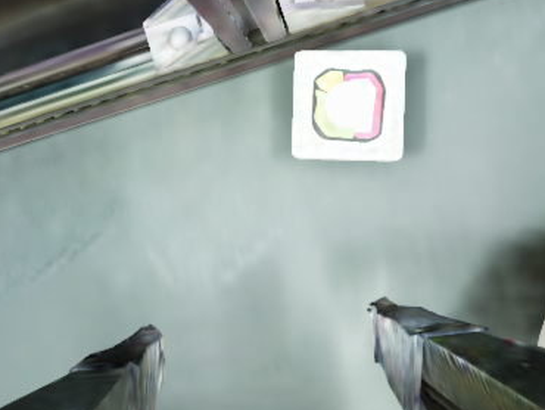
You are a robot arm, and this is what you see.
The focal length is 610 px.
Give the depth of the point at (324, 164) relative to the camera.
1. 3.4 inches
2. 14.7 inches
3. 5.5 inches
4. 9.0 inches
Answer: 4.
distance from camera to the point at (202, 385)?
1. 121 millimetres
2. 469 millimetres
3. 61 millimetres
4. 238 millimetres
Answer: 4.
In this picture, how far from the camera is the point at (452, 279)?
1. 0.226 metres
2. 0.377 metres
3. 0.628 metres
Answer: 1.
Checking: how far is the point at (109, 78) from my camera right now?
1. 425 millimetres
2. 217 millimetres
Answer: 2.
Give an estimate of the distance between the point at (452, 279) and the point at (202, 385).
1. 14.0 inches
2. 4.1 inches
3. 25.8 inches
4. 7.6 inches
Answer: 2.
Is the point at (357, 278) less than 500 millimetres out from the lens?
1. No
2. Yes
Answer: 2.
